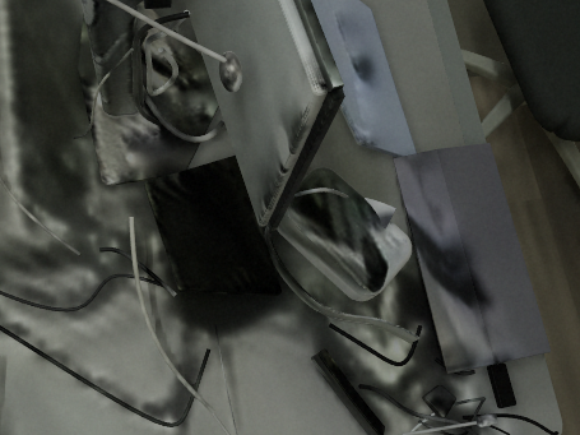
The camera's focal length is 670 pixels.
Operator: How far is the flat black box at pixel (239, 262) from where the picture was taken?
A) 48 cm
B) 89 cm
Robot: B)
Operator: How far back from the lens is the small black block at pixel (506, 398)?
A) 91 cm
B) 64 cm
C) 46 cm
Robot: A)
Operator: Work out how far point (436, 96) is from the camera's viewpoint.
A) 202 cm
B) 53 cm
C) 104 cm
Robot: C)
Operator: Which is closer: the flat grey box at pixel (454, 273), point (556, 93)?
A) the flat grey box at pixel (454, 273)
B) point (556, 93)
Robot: A)
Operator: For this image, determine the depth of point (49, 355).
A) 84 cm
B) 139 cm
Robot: A)
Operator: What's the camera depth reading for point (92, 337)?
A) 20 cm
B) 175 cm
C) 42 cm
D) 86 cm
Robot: D)
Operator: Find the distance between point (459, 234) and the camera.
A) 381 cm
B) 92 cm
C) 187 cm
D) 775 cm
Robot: B)
